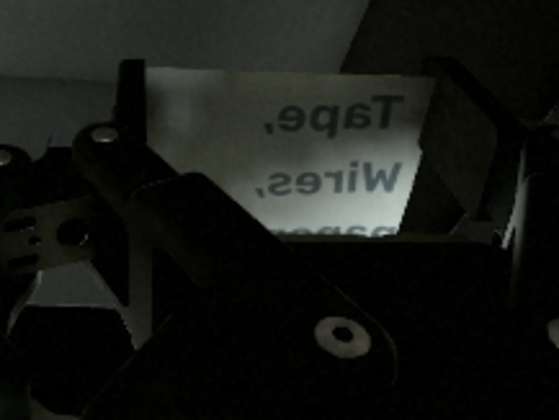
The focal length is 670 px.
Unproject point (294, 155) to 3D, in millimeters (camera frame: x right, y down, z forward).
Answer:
(3, -14, 169)

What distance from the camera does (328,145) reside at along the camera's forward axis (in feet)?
0.55

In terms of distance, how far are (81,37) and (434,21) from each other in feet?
0.80

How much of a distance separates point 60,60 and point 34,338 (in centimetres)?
45.1

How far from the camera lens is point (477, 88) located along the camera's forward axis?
0.15 metres

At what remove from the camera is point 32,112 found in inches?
18.73

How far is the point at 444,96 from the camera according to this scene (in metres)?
0.16

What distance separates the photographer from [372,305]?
0.09 metres

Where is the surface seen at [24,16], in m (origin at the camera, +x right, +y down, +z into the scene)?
(-0.182, -0.138, 0.443)

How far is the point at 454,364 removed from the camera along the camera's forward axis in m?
0.09

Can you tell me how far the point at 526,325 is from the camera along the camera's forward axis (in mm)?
84

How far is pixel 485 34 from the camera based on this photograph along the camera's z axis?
350 mm

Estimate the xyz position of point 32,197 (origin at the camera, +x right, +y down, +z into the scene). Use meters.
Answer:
(-0.041, -0.002, 0.107)

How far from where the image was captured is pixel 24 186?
104 millimetres

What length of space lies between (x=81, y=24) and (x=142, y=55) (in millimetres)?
56
